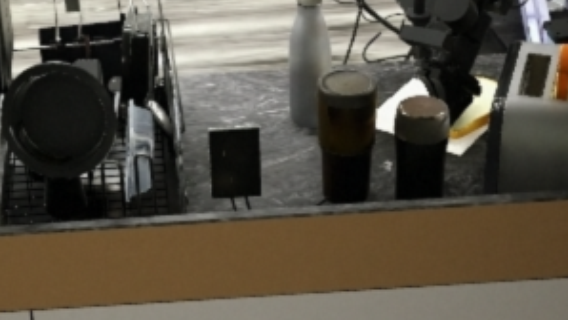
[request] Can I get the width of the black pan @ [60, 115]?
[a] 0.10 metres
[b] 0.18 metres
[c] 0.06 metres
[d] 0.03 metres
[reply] [b]
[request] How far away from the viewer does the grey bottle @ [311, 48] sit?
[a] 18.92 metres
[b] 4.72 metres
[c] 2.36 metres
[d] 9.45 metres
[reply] [c]
